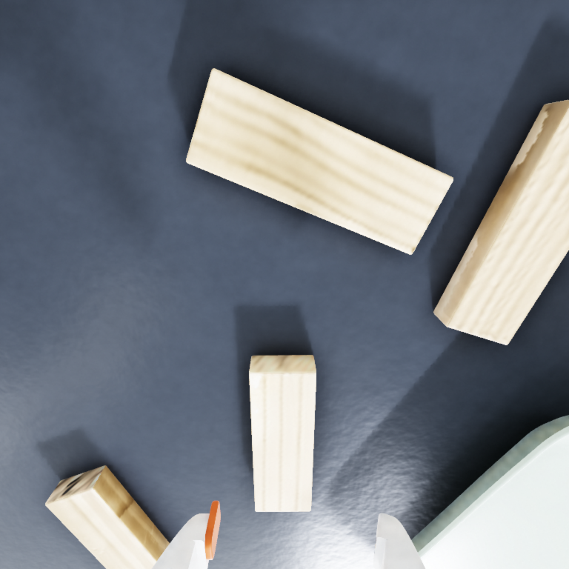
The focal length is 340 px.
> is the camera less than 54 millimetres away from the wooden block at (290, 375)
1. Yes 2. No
2
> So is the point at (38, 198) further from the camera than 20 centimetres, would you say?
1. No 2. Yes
1
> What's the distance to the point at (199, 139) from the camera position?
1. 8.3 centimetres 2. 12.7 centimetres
1
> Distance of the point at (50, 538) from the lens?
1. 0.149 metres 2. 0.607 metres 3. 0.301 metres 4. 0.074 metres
1
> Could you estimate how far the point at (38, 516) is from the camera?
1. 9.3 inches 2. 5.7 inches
2
